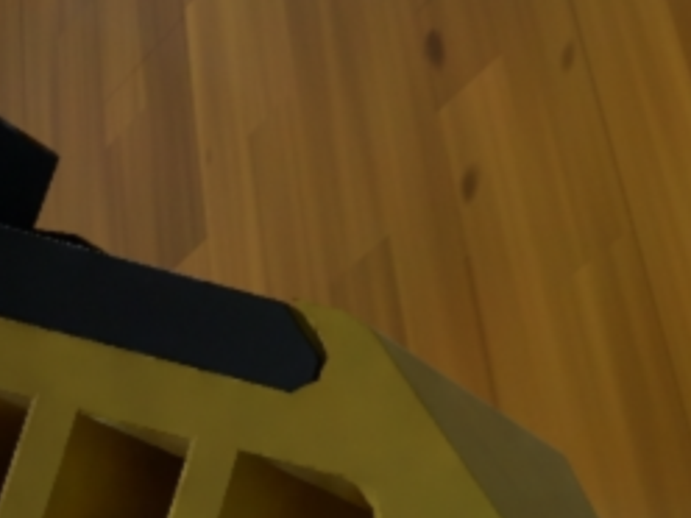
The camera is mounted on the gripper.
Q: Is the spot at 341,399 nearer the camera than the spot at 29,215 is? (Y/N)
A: Y
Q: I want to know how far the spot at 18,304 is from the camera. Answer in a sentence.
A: That's 113 mm.
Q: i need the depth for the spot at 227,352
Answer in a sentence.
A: The camera is 109 mm from the spot at 227,352.
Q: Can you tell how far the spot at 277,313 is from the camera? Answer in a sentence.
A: It's about 110 mm away.
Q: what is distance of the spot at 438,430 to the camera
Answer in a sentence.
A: I'd estimate 105 mm.
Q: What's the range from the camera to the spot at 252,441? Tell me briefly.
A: Somewhere near 107 mm.
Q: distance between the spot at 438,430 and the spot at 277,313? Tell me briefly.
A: ~13 mm
